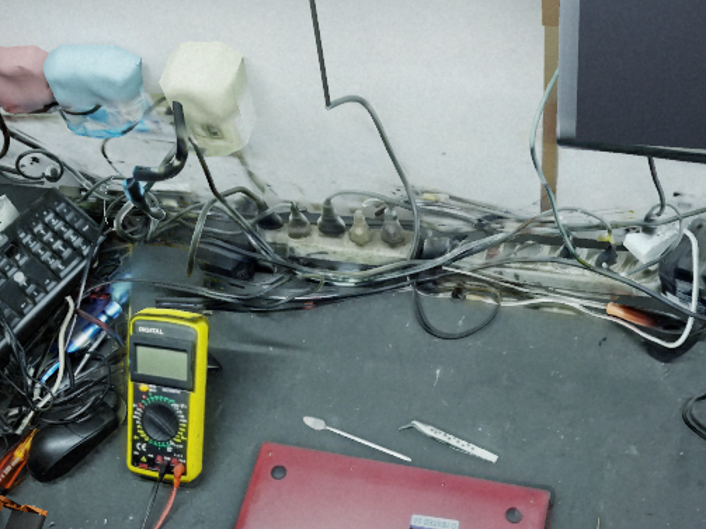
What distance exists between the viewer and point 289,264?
132.9 cm

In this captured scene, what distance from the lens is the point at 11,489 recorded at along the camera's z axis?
1.26 m

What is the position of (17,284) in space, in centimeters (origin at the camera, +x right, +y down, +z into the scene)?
(-42.6, 2.5, 131.1)

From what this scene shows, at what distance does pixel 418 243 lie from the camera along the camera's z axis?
4.349ft

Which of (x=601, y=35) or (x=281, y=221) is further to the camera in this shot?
(x=281, y=221)

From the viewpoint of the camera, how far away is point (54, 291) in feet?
4.25

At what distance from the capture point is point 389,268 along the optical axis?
1.30 metres

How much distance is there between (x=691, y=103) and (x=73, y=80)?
69.8cm

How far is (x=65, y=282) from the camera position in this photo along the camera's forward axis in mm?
1296

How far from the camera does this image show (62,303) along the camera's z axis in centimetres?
135.6

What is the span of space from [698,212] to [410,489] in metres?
0.45

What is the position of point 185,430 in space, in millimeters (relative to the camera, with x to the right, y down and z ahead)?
(-194, 192, 1193)

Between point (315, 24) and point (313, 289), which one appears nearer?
point (315, 24)

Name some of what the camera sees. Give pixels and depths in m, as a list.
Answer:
- yellow multimeter [177, 453]: 1.202 m
- black computer mouse [49, 442]: 1.237 m

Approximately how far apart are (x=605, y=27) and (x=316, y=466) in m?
0.60

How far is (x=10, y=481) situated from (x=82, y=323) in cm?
22.5

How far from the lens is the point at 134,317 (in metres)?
1.19

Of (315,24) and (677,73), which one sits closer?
(677,73)
